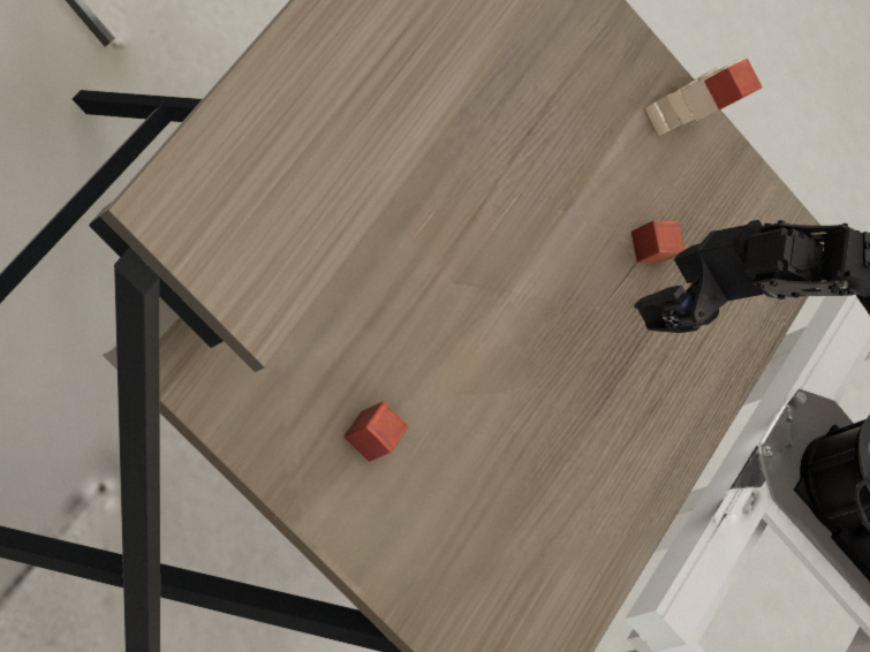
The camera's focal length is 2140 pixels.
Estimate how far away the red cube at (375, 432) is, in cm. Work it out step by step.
Actual size: about 4.1 cm
Edge pixels: (357, 450), (395, 413)
Size in pixels = sqrt((395 - 357)^2 + (450 - 413)^2) = 53 px
Distance from the camera = focal length * actual size / size in pixels = 2140 * 4.1 / 53 = 165.5 cm
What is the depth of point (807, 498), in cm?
186.7
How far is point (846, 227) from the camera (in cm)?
149.4
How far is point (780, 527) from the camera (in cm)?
185.5
